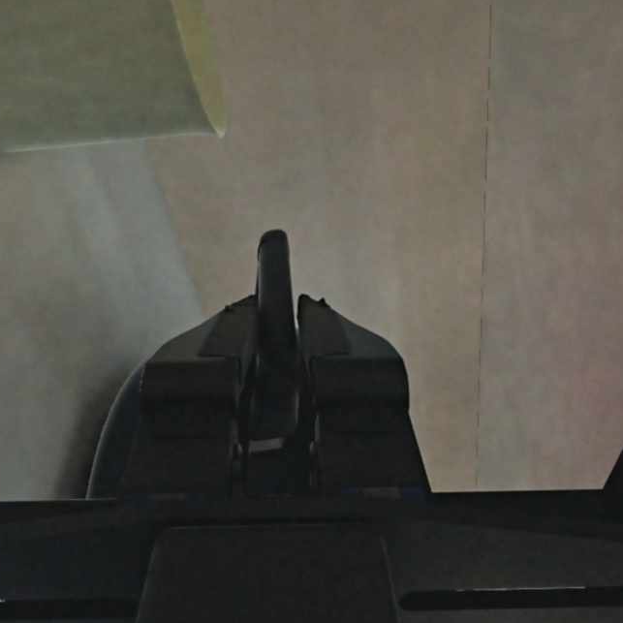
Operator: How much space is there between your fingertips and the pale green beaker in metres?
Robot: 0.121 m
